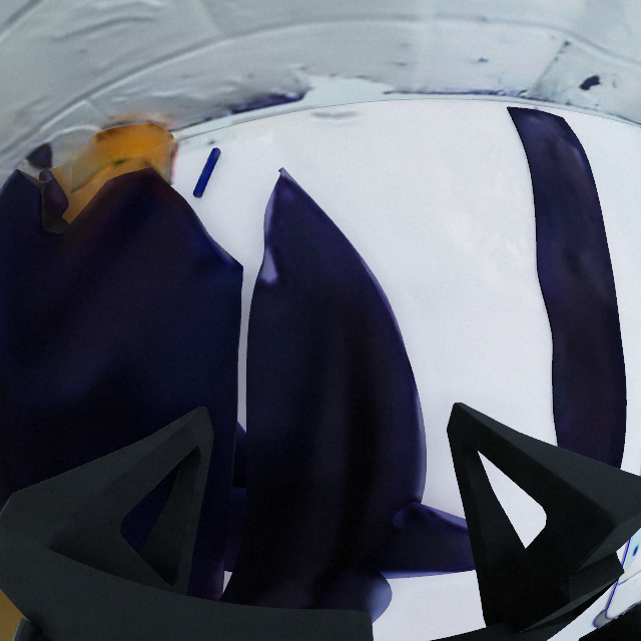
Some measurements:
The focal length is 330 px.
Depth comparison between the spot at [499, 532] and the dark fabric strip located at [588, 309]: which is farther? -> The dark fabric strip located at [588, 309].
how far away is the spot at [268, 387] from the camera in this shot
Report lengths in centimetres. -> 11.9 centimeters.
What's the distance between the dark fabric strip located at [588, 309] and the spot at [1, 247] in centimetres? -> 32.5 centimeters.
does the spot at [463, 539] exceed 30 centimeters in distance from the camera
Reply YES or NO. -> NO.
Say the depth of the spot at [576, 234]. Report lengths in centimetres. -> 14.1 centimeters.
